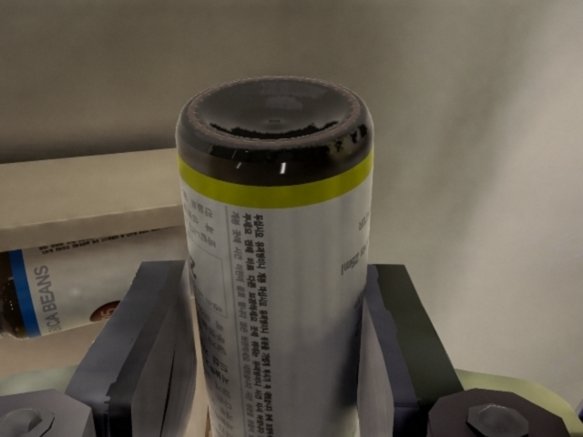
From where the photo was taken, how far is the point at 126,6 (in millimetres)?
135

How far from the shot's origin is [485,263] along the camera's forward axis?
258 millimetres

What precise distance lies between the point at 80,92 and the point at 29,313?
0.165 ft

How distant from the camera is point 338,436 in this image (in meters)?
0.095

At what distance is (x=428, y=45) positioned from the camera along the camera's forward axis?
17.5cm

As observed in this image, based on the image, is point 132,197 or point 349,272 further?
point 132,197

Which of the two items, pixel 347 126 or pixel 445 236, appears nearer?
pixel 347 126

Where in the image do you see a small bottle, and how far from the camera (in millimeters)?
[289,176], 68 millimeters

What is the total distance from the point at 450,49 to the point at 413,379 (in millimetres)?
134

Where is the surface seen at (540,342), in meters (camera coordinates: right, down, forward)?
(0.128, 0.064, 0.328)

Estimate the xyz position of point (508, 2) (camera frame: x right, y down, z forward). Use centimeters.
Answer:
(6.0, -6.0, 17.7)

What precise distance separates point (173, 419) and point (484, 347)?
0.253m

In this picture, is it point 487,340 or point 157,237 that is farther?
point 487,340

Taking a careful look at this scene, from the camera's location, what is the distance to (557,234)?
26.6cm

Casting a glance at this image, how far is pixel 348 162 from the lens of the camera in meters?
0.070

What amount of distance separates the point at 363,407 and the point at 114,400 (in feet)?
0.128

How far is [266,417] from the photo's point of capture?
0.088 metres

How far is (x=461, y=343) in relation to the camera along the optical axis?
29.3cm
